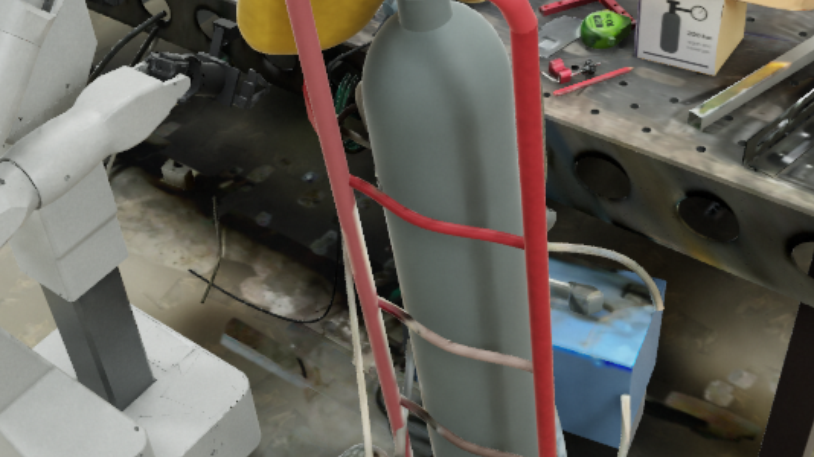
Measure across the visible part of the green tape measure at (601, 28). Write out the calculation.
Physical span: about 9.5 cm
Edges: (580, 28), (631, 28)
Span in pixels = 631 - 580 = 51 px
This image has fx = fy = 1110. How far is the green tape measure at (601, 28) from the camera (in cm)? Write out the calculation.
Distance = focal length * physical span / span in pixels = 1110 * 9.5 / 51 = 206.8 cm
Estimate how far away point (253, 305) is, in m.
2.897
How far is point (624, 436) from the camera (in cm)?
209.4
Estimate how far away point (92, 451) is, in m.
2.156
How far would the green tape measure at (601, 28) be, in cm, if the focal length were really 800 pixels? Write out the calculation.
Distance = focal length * physical span / span in pixels = 800 * 9.5 / 51 = 149.0 cm
